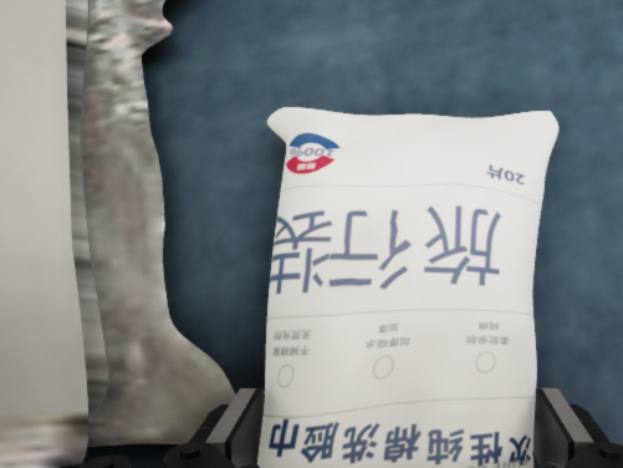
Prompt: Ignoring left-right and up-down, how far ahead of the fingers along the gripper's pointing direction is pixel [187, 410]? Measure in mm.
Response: Approx. 6 mm.

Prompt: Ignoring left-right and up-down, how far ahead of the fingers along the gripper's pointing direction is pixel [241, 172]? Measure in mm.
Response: Approx. 55 mm.

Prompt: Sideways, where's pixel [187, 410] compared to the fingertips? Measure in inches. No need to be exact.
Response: I'd say 3 in to the left.

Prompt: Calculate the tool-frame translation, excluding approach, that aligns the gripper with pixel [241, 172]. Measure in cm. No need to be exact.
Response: Go 6 cm to the left and 8 cm up.

